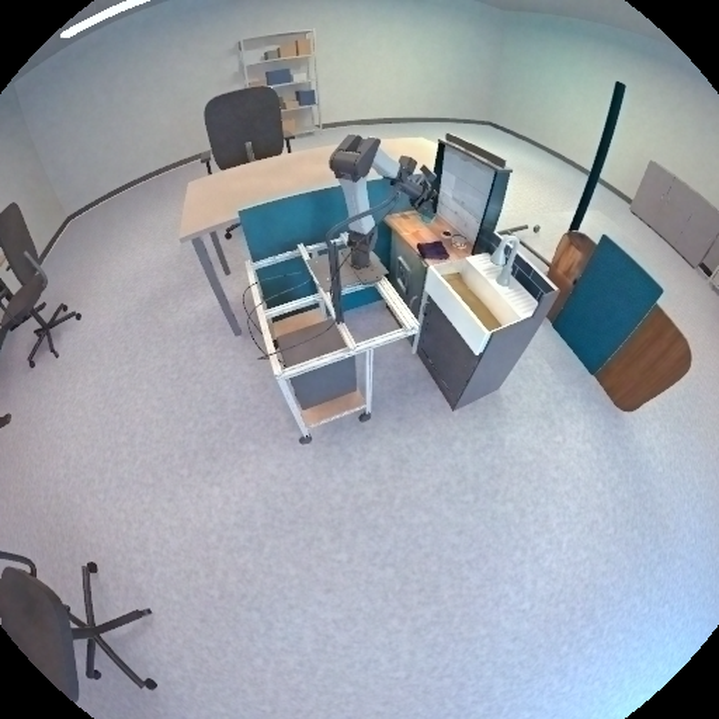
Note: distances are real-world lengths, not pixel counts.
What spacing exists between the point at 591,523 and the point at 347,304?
1611mm

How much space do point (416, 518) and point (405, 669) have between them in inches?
24.10

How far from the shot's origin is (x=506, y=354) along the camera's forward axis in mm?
1029

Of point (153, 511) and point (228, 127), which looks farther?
point (228, 127)

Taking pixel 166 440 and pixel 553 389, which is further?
pixel 553 389

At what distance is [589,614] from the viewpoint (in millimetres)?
699

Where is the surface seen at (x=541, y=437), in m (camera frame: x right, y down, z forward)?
(0.820, 0.351, 1.192)

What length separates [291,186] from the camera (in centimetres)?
114.2

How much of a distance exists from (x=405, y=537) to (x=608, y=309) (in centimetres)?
138.3

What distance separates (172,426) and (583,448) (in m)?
1.949

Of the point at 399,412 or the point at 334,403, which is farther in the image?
the point at 399,412

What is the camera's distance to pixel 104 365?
145.7cm

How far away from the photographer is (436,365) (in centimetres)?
130.3

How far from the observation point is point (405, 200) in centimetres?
121.1

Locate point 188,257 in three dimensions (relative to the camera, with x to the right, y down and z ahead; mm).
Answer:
(-1305, -779, 2019)

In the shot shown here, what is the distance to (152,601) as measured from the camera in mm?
778

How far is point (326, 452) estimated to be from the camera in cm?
119.5

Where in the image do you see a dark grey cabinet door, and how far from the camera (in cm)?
(457, 360), 111.3 cm
